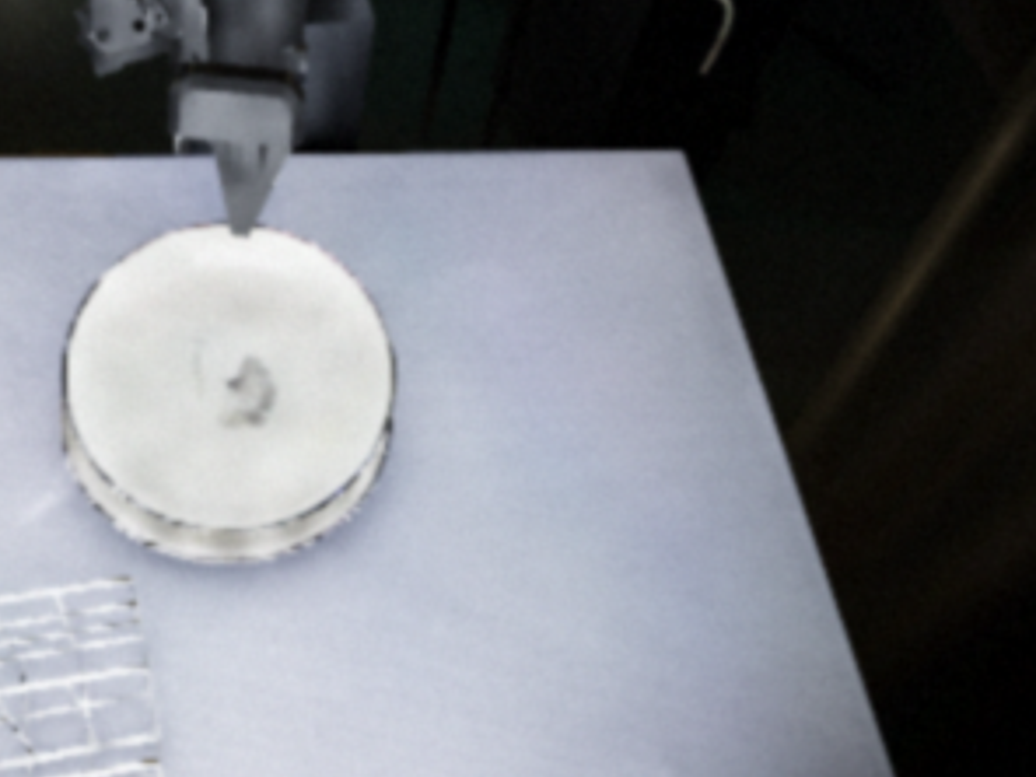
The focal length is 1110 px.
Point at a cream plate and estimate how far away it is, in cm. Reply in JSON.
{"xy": [190, 393], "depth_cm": 61.5}
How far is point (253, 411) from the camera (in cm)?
61.7
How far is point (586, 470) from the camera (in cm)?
65.0
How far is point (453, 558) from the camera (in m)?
0.613
